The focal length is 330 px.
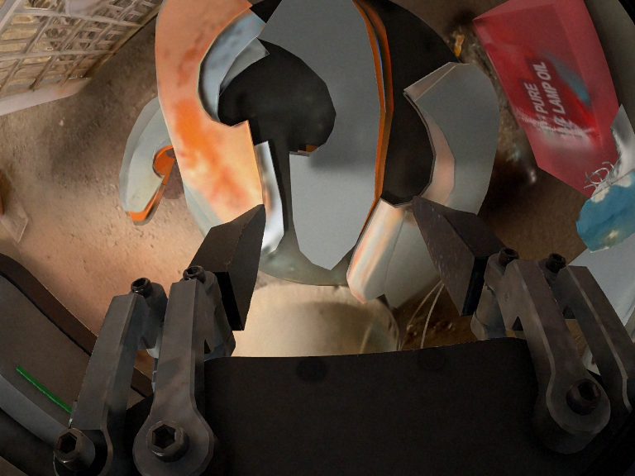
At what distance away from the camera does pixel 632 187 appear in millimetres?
195

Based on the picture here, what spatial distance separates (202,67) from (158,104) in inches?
7.88

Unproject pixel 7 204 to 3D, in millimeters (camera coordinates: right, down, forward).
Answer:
(-568, -61, 401)

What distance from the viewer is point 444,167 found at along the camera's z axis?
17.6 centimetres

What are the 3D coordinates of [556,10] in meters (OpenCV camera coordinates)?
(0.205, -0.195, 0.176)

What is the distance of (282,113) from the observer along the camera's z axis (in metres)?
0.172

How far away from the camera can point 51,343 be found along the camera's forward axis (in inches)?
16.33

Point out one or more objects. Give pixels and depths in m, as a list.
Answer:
- white plastic crate [19,93]: 0.214 m

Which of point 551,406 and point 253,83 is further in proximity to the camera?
point 253,83

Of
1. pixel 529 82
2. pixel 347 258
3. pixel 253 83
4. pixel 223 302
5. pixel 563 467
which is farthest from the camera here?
pixel 529 82

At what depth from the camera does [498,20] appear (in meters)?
0.268

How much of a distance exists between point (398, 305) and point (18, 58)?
0.378 m

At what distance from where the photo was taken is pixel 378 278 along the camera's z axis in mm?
212

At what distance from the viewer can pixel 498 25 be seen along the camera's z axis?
0.275 m

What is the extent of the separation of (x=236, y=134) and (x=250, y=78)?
0.032 m

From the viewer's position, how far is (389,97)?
0.165 meters

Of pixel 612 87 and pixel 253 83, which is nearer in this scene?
pixel 253 83

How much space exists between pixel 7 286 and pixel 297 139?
1.937 ft
